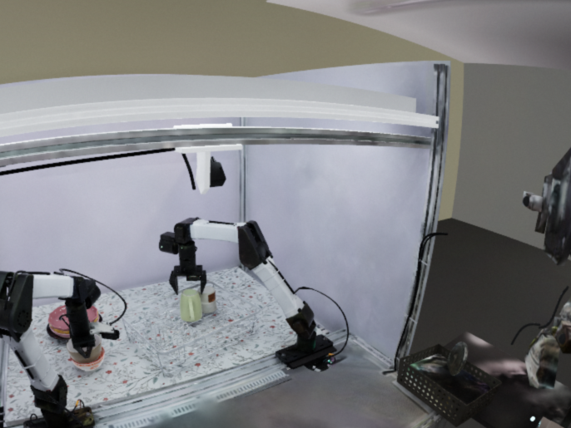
If you stretched a string from the storage basket at (x=445, y=391) straight to the light green mug at (x=191, y=307), how long would it be, in metres?
=> 0.87
Work out how far the storage basket at (x=445, y=391) is from the camera's viewpoint. [metres]
=> 0.85
Estimate depth: pixel (x=92, y=193). [metres]
=> 1.40
